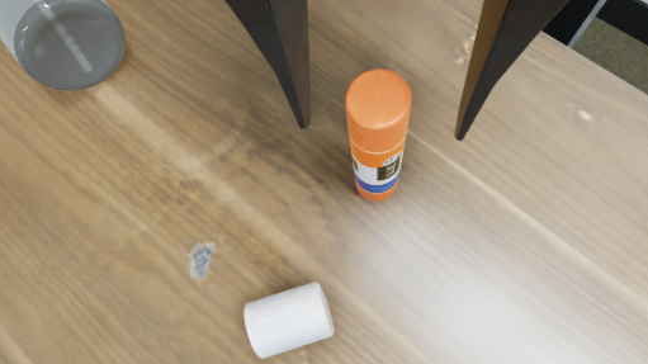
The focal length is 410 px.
What gripper opening do I need for the white bottle cap located at <296, 327>?
A: 1.3 inches B: 2.3 inches
A
So how long's the white bottle cap located at <296, 327>?
A: 1.9 inches B: 1.0 inches C: 0.5 inches
A
What's the depth to the pump dispenser bottle located at <88, 47>?
A: 2.6 inches B: 11.2 inches C: 1.2 inches D: 5.3 inches
B
How much is the distance from the orange glue stick located at <372, 170> to the pump dispenser bottle located at <88, 47>?
A: 5.3 inches B: 8.7 inches C: 3.2 inches D: 2.0 inches
B
